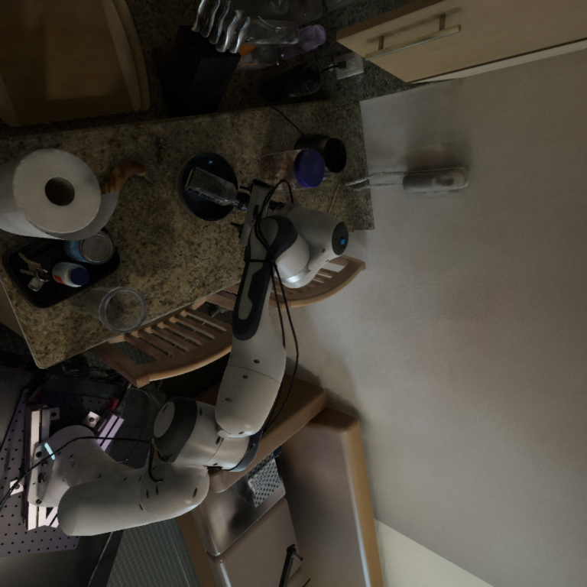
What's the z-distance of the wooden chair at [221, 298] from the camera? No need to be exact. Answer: 1.5 m
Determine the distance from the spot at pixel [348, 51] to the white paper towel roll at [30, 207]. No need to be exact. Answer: 1.2 m
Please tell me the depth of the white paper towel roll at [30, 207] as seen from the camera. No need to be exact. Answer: 0.7 m
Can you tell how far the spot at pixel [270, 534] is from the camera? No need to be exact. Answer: 2.4 m
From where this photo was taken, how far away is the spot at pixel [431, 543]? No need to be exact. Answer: 2.1 m
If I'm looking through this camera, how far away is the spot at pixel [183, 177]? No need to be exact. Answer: 1.2 m
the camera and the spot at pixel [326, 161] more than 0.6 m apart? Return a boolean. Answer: true
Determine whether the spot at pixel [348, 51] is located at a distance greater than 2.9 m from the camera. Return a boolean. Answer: false
